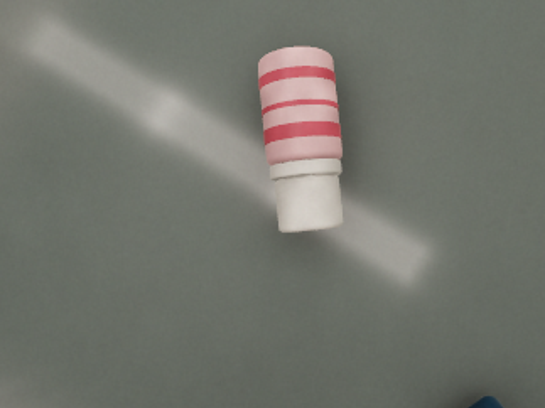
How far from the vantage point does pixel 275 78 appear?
6.90 inches

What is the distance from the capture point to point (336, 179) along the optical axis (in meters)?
0.180

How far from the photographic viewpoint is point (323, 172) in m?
0.174

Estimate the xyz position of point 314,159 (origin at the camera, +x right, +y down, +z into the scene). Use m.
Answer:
(0.018, -0.018, 0.173)

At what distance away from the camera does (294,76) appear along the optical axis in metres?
0.172

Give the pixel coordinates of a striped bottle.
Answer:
[289, 149]

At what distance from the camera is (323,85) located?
175 mm

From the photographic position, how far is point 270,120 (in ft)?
0.586

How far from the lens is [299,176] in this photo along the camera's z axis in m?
0.176

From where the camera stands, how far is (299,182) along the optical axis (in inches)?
6.87
